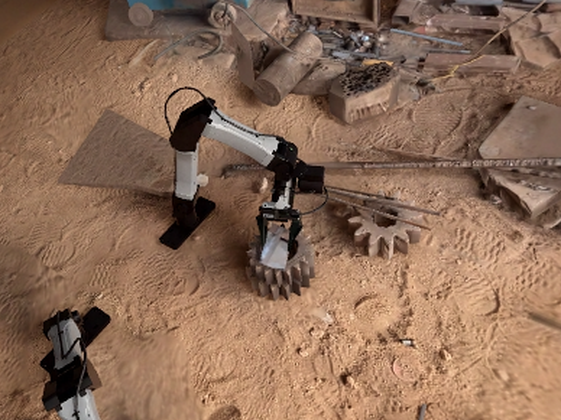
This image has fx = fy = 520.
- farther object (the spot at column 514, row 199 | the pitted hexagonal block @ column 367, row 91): The pitted hexagonal block @ column 367, row 91
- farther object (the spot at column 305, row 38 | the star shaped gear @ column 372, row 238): The spot at column 305, row 38
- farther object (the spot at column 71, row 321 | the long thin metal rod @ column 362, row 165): The long thin metal rod @ column 362, row 165
